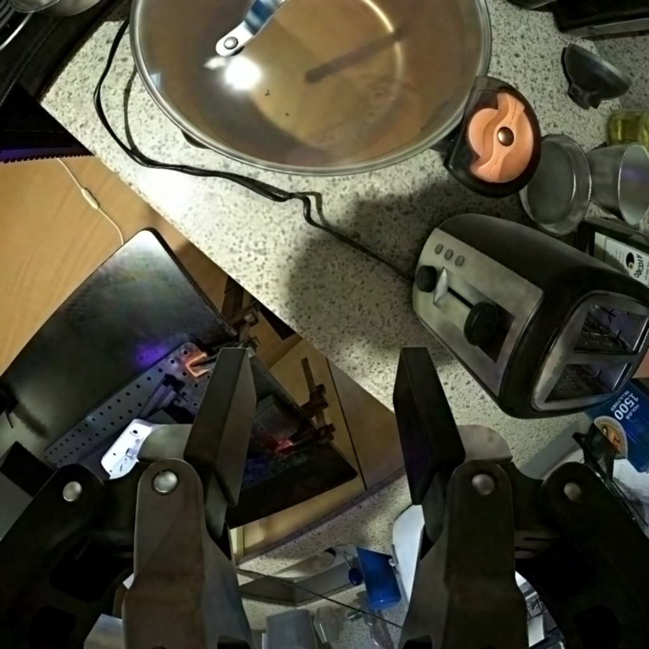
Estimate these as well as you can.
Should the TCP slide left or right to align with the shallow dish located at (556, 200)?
I'm going with right.

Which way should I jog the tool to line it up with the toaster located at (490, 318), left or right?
The answer is right.

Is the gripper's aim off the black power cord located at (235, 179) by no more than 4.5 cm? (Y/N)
N

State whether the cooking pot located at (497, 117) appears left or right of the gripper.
For the cooking pot located at (497, 117), it's right.

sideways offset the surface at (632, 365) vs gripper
32.7 cm to the right, more or less.

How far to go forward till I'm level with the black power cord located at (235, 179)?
24.1 cm or so.

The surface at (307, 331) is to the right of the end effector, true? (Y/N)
N

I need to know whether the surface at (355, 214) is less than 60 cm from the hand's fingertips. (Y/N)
Y

